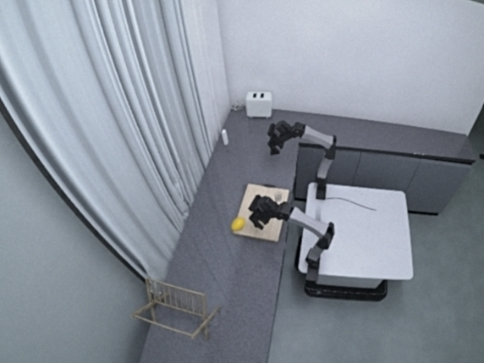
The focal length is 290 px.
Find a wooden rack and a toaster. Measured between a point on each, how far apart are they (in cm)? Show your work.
Wooden rack: pixel (206, 321), depth ≈ 117.4 cm
Toaster: pixel (257, 100), depth ≈ 232.4 cm
Offset in the image plane ≈ 120.1 cm
Depth offset = 232.4 - 117.4 = 115.0 cm
Straight-line distance = √(offset in the image plane² + depth offset²) = √(120.1² + 115.0²) = 166.3 cm
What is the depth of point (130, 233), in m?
1.161
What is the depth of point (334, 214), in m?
1.910
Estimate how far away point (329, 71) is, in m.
2.172
